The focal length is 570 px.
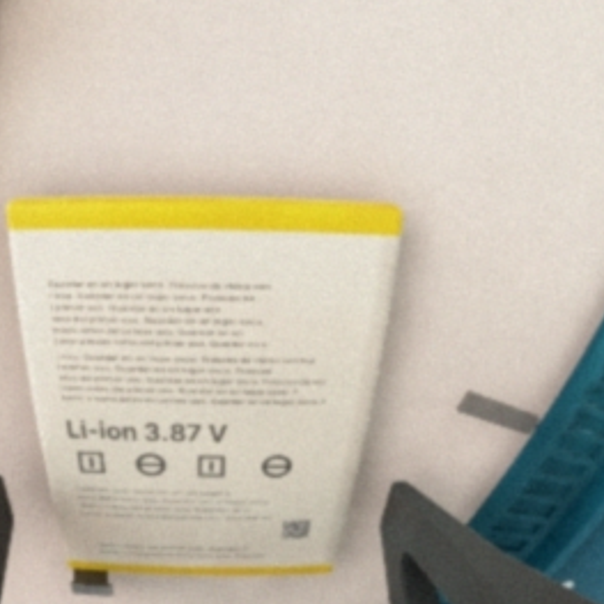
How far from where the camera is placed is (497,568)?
0.07 metres

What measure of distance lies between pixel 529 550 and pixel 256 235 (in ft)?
0.37

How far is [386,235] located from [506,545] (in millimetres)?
94

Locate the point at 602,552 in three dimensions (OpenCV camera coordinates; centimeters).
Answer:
(9.5, 7.4, 14.6)

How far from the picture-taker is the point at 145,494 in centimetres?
10.8

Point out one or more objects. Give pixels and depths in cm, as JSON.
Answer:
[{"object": "white battery", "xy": [230, 320], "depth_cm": 9.4}]

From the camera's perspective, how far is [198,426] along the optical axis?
0.336 ft

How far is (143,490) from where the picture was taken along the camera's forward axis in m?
0.11

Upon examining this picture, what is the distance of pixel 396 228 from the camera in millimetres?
91

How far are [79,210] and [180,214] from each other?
0.052 ft

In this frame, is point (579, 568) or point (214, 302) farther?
point (579, 568)

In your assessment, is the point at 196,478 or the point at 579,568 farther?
the point at 579,568

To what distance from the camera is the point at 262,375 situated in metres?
0.10

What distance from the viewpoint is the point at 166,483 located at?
10.8cm

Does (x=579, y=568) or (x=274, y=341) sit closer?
(x=274, y=341)

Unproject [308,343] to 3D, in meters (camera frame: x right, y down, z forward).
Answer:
(0.001, 0.007, 0.098)

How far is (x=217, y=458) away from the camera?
4.19 inches
